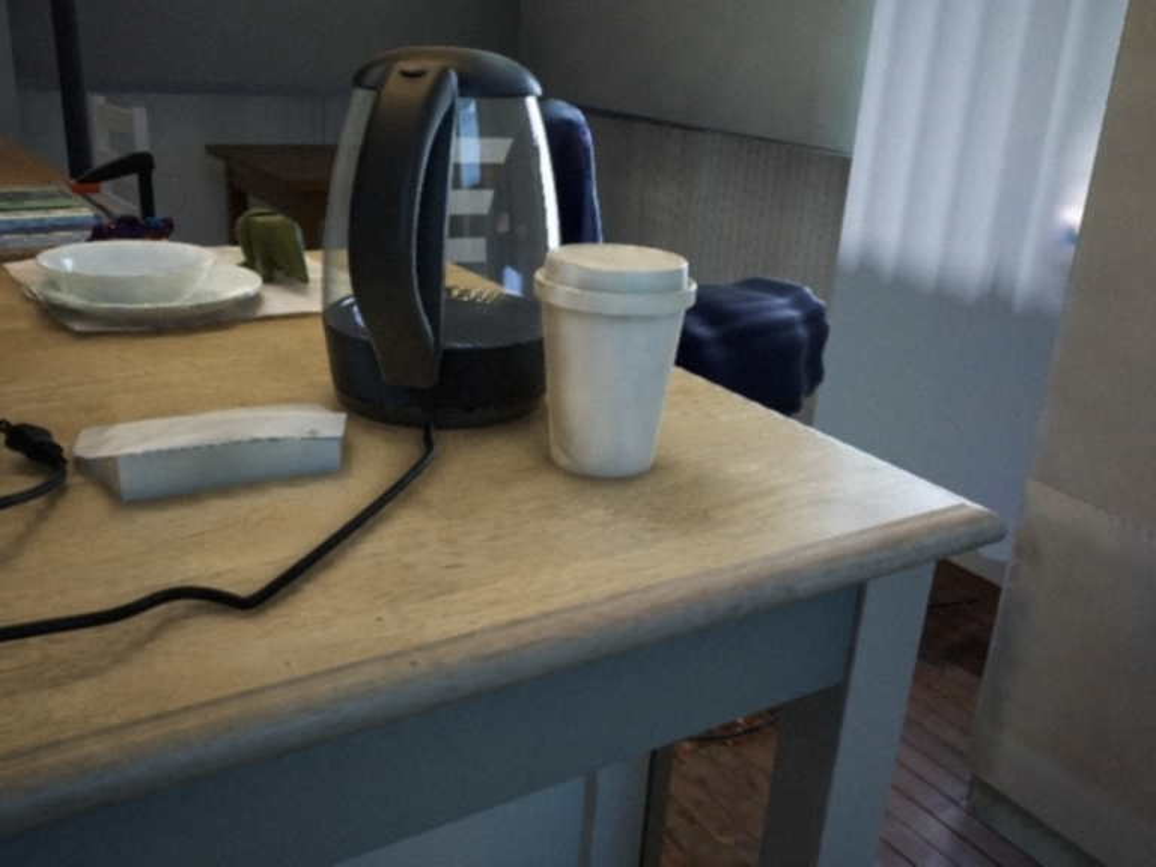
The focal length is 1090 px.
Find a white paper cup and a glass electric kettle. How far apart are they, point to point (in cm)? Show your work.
White paper cup: pixel (619, 423), depth ≈ 60.1 cm
Glass electric kettle: pixel (404, 337), depth ≈ 60.8 cm
Offset in the image plane ≈ 12.9 cm
Depth offset = 60.8 - 60.1 = 0.7 cm
Total distance = √(offset in the image plane² + depth offset²) = √(12.9² + 0.7²) = 12.9 cm
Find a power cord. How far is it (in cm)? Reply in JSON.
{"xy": [222, 595], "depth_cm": 45.8}
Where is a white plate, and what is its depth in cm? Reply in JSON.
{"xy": [226, 286], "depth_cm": 93.5}
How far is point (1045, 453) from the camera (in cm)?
151.5
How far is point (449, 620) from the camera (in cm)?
46.1
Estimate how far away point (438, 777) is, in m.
0.495
